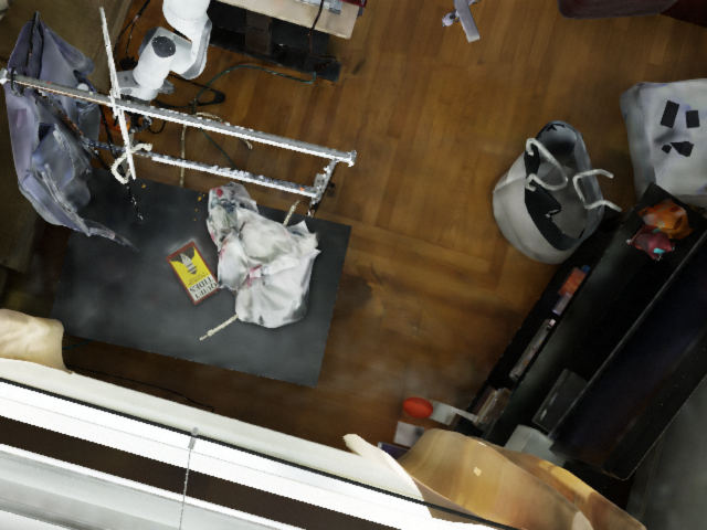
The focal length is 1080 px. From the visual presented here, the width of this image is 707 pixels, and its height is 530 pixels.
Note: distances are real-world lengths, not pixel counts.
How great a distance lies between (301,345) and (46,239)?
1.097 meters

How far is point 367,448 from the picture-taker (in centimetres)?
283.8

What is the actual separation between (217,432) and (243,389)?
2.629 feet

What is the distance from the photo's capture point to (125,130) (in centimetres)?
263.5

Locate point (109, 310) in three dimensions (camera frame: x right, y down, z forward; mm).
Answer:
(-799, 150, 3536)

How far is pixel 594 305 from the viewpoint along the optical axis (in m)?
3.590

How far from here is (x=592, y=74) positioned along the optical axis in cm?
420.9

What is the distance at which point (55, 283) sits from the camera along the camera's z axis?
3.971 metres

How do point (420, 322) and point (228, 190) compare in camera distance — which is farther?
point (420, 322)

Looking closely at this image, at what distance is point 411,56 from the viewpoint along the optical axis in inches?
163.34

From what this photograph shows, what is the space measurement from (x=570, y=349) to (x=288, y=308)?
0.942 metres

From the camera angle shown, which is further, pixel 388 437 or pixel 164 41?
pixel 388 437

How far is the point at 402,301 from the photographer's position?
4.081m

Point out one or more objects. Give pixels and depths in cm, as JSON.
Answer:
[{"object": "crumpled white cloth", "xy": [274, 298], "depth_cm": 352.8}, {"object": "white clothes hanger", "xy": [111, 54], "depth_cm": 258.7}, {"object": "metal clothes rack", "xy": [338, 155], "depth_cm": 243.0}, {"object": "yellow book", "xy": [188, 264], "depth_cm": 354.9}]

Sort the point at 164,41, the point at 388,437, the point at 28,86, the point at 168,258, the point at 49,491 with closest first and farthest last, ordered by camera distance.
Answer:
the point at 49,491 < the point at 28,86 < the point at 164,41 < the point at 168,258 < the point at 388,437

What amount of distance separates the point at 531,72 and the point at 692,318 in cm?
144.9

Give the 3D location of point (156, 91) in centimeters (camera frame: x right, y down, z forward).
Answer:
(-55.3, -48.8, 302.3)

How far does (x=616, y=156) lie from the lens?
4.195m
